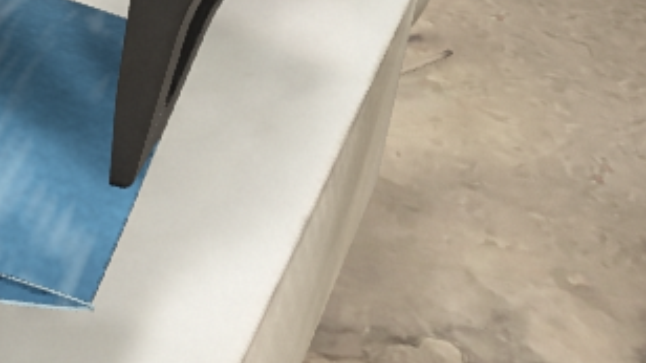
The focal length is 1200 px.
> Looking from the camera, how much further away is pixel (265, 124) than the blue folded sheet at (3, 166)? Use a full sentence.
Behind the blue folded sheet at (3, 166), at a greater camera distance, sits pixel (265, 124), by 10.6 cm.
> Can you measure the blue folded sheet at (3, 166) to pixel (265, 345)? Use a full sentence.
The 3D distance between the blue folded sheet at (3, 166) and pixel (265, 345) comes to 9.0 cm.
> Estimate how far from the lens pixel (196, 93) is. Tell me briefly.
Measured from the camera, pixel (196, 93) is 31.8 cm away.
